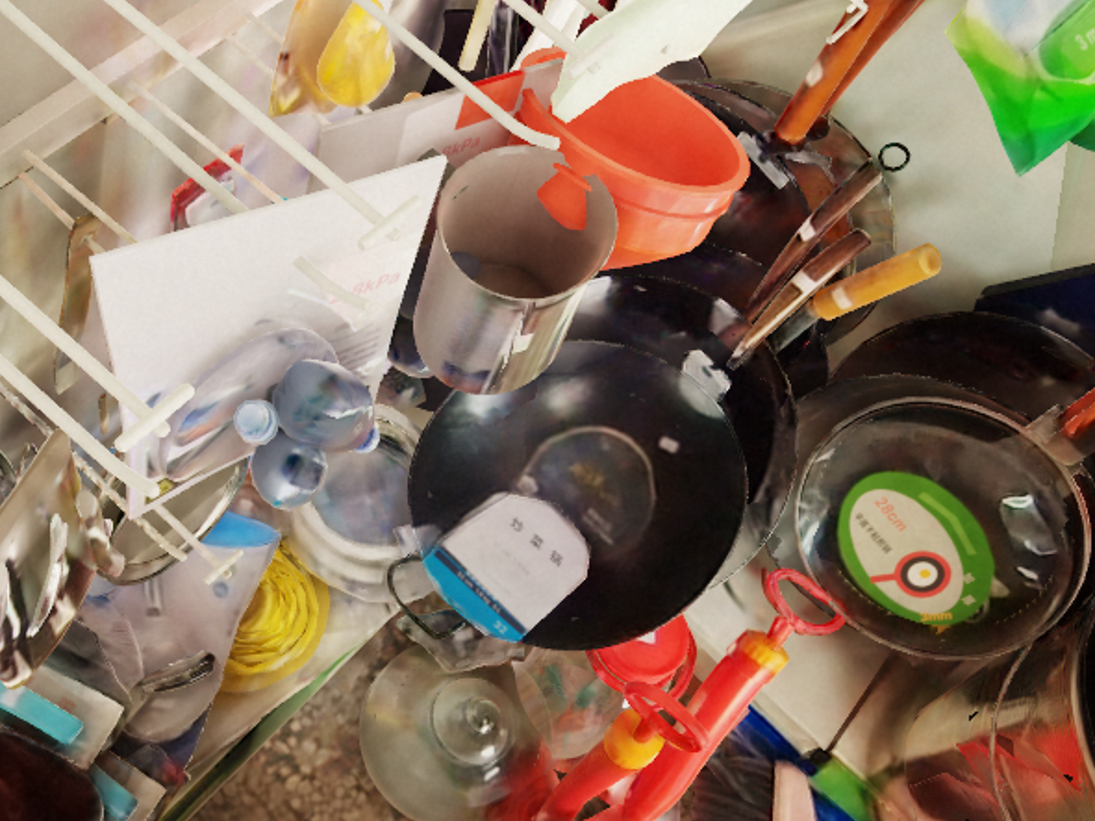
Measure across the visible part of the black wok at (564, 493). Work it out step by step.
Actual size ≈ 34.0 cm
Opposite edges: (407, 479), (744, 511)
Size in the image = √((744 − 407)² + (511 − 479)²) = 339 px
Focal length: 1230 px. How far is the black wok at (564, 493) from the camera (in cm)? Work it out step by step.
Depth = focal length × actual size / size in the image = 1230 × 34.0 / 339 = 123.4 cm
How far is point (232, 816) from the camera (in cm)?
140.3
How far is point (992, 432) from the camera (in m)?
1.145
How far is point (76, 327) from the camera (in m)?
0.856
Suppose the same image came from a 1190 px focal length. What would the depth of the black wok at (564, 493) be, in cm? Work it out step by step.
Depth = focal length × actual size / size in the image = 1190 × 34.0 / 339 = 119.4 cm
